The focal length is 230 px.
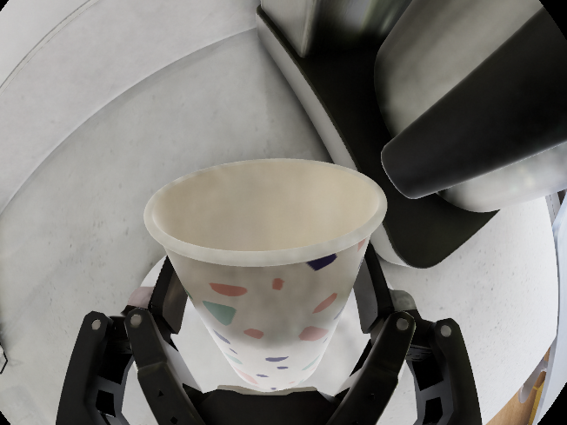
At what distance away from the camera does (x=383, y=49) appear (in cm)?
11.4

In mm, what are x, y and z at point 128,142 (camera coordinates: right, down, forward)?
(-139, -63, 171)

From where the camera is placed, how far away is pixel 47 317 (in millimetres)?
148

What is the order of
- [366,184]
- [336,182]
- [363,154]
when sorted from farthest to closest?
[363,154], [336,182], [366,184]

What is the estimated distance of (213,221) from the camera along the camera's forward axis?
11.9 centimetres

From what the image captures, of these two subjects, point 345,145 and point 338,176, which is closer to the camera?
point 338,176

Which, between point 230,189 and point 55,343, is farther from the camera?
point 55,343

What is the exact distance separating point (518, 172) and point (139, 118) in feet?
0.881

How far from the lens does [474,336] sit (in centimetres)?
16.8

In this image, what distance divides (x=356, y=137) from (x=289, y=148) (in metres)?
0.057

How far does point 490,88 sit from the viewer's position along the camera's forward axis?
3.0 cm

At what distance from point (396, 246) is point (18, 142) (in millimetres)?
352

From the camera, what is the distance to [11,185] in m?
0.144

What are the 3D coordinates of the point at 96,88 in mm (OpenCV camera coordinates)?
(-175, -118, 147)

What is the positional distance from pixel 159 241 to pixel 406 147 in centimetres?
7.7

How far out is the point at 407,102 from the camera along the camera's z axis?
10.0 cm

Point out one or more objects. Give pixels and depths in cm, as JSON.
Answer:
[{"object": "speckled paper cup", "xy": [283, 218], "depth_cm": 13.4}]

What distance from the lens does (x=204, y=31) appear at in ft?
0.538
